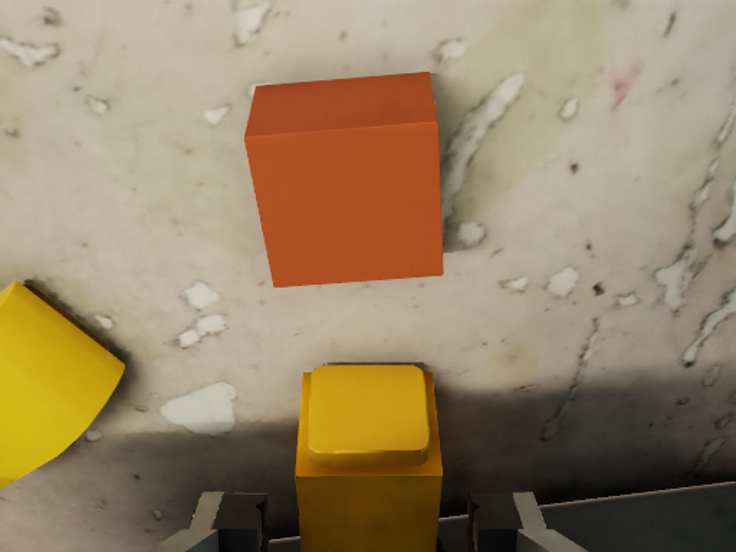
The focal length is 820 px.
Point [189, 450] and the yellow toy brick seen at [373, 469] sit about 2.5 inches from each other.
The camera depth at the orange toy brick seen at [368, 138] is 5.2 inches.
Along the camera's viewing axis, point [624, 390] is 8.0 inches out.
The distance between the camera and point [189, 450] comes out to 8.5 inches.
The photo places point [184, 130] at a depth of 6.2 inches.
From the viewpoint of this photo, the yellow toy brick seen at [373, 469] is 6.9 inches away.
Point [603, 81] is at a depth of 6.0 inches.
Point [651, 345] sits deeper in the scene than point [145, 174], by 1.2 inches.
